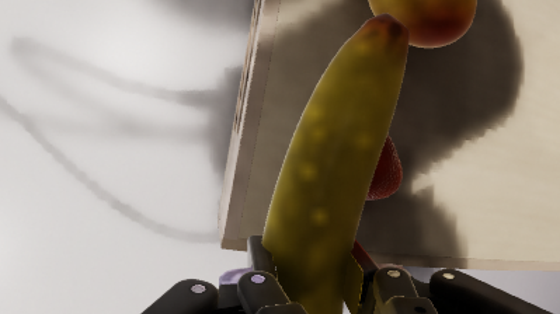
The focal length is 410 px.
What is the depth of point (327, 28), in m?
0.217
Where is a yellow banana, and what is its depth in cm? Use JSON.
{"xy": [310, 267], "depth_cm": 14.1}
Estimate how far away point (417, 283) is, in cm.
12.6
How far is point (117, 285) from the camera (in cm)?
29.7
